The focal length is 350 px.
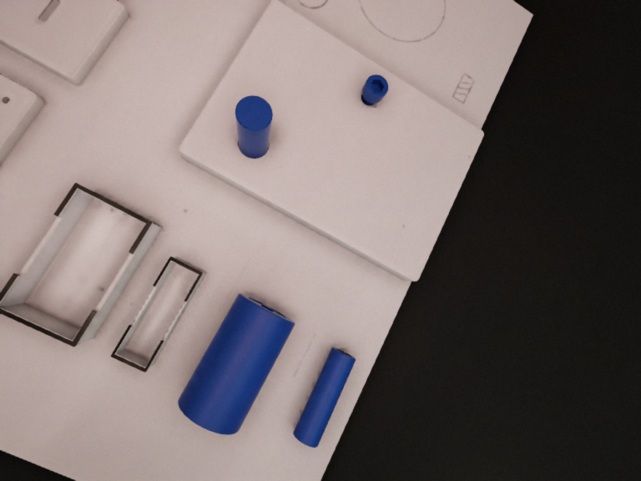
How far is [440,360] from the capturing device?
21.8 centimetres

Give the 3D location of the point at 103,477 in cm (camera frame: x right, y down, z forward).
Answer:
(-10.8, 11.7, 17.2)

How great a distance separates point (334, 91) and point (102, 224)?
14.6 centimetres

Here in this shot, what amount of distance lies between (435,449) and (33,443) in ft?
0.71

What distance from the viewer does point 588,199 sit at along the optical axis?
25.2cm

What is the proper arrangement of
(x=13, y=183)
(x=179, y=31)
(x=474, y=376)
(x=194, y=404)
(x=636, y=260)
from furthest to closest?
(x=636, y=260), (x=474, y=376), (x=179, y=31), (x=13, y=183), (x=194, y=404)

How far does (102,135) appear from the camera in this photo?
186mm

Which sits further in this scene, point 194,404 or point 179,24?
point 179,24

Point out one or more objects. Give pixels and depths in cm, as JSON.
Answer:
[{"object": "blue peg", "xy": [249, 107], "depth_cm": 15.2}, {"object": "large blue cylinder", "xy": [244, 336], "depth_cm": 16.0}, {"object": "thin blue rod", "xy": [312, 429], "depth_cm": 17.9}]

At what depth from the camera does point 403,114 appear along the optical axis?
8.14 inches

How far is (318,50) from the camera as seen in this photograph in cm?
20.0

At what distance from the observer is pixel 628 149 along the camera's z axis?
0.864 feet

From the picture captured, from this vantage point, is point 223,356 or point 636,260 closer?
point 223,356

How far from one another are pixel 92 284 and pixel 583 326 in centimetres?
31.0

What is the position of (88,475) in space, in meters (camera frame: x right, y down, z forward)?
(-0.114, 0.116, 0.171)

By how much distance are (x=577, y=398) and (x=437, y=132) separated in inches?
8.01

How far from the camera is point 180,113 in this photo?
19.5cm

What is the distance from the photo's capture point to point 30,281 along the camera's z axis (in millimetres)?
165
